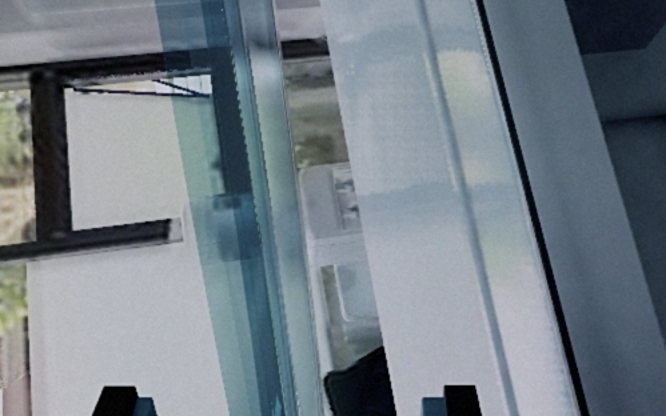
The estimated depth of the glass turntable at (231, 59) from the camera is three inches.
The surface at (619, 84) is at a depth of nineteen inches.
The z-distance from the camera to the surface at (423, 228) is thirteen inches.
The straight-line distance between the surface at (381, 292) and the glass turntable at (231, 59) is fifteen inches.
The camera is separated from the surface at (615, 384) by eight inches.
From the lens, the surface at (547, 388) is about eight inches away.
